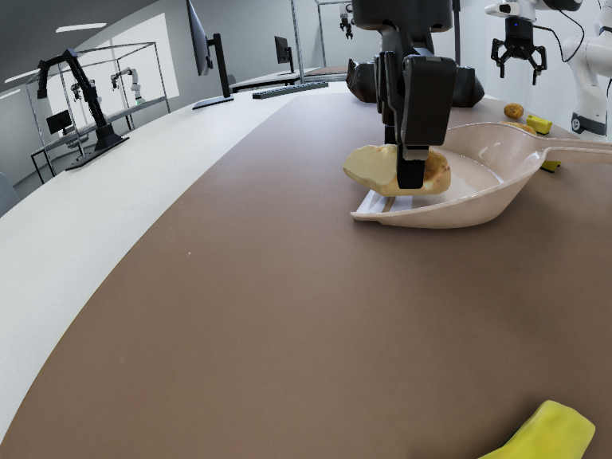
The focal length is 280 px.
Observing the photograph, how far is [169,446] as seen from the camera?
3.59 inches

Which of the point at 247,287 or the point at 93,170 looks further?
the point at 93,170

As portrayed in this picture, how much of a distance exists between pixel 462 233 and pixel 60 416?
31.0cm

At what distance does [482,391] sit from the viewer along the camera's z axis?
9.8 cm

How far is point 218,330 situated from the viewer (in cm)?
15.0

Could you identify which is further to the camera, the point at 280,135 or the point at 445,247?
the point at 280,135

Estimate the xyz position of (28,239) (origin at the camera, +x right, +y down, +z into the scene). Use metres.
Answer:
(-0.445, 0.016, 0.290)

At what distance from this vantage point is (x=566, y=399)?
0.077 meters

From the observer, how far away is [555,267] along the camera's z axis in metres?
0.150

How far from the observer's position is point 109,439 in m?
0.089

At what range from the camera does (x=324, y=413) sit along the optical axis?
0.105 meters

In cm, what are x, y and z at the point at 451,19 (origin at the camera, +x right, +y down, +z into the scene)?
(10.0, -14.4, 13.5)

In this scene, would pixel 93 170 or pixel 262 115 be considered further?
pixel 262 115

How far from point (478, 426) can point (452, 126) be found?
517 mm

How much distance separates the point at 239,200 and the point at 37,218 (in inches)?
17.57

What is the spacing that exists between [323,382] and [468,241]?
14.9 centimetres

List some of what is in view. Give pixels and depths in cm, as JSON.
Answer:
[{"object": "yellow block", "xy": [535, 124], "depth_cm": 42.9}, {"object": "long black bar", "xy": [264, 96], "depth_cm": 99.3}]

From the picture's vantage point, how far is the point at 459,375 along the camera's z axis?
109 mm
